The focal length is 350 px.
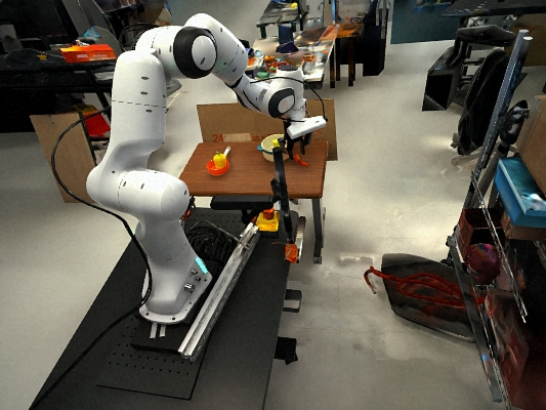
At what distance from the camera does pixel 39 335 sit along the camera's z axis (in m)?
1.71

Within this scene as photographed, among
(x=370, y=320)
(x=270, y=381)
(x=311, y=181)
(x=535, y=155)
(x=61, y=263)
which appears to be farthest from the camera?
(x=61, y=263)

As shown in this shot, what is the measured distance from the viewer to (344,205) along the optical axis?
203.2 cm

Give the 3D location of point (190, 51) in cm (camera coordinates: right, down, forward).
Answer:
(-16.8, -31.2, 72.1)

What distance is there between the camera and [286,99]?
1095mm

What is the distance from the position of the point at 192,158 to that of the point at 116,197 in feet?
2.50

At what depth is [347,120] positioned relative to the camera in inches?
105.41

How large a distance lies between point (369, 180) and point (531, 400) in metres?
1.41

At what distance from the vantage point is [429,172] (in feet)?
6.98

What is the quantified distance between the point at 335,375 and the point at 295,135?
0.94 metres

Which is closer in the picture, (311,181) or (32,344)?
(311,181)

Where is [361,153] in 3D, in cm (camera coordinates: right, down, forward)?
(59.6, -35.0, 236.3)

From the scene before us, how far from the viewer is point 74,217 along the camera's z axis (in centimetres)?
230.4

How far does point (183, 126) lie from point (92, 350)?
2.25 meters

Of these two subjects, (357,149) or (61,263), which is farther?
(357,149)

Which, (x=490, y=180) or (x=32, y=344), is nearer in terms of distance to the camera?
(x=490, y=180)

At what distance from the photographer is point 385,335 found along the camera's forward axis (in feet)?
4.78

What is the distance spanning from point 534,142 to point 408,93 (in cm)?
210.7

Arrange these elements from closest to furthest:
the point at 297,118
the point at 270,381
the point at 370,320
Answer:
the point at 297,118, the point at 270,381, the point at 370,320

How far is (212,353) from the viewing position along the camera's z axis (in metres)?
0.93

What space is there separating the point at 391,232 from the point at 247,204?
1.14 m

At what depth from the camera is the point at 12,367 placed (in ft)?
5.27

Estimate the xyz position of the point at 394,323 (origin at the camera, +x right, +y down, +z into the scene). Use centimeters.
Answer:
(52.0, 50.4, 148.7)
